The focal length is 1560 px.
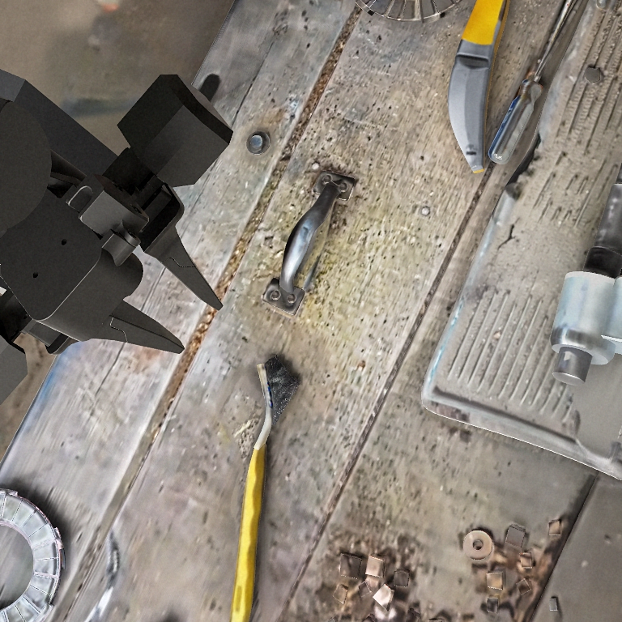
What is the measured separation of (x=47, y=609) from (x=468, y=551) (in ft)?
0.908

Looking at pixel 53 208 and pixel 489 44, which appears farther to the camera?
pixel 489 44

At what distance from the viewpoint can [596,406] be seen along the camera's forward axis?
3.114ft

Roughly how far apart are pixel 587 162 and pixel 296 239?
0.627ft

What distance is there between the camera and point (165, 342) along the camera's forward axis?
0.809 meters

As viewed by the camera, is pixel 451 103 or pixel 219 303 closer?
pixel 219 303

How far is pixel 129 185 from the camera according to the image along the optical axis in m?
0.761

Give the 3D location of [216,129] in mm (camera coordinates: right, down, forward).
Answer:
(-45, -86, 739)

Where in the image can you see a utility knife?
[472, 66]

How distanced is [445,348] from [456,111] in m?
0.155

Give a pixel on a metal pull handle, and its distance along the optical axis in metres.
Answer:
(289, 301), 1.022 metres

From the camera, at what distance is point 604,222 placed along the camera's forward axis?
94.5 cm

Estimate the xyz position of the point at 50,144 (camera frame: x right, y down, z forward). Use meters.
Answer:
(-0.198, -0.127, 1.187)

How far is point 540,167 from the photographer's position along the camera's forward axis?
992mm

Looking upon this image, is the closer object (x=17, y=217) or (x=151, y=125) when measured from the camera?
(x=17, y=217)

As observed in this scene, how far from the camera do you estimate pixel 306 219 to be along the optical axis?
1.009 m

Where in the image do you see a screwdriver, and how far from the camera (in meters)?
(520, 104), 0.997 meters

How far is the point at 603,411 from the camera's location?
3.108ft

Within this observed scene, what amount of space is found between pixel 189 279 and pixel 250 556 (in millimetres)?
254

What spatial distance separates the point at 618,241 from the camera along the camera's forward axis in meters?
0.940
